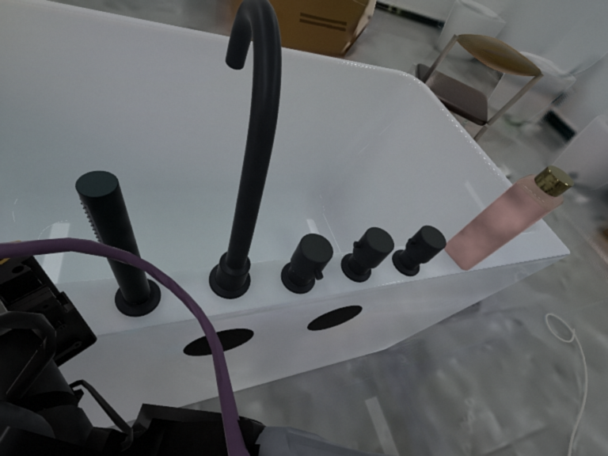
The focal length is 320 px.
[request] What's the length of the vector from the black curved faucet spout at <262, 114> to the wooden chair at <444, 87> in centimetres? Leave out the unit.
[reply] 158.7
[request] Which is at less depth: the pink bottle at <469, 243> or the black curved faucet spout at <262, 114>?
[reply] black curved faucet spout
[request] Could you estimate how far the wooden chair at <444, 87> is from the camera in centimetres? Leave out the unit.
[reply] 156.5
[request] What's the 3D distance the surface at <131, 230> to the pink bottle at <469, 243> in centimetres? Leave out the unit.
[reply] 51.9
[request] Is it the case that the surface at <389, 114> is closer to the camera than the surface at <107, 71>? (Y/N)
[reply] N
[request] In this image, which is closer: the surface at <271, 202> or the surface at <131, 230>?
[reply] surface at <131, 230>
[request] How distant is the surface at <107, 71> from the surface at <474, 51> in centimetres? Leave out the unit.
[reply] 130.9
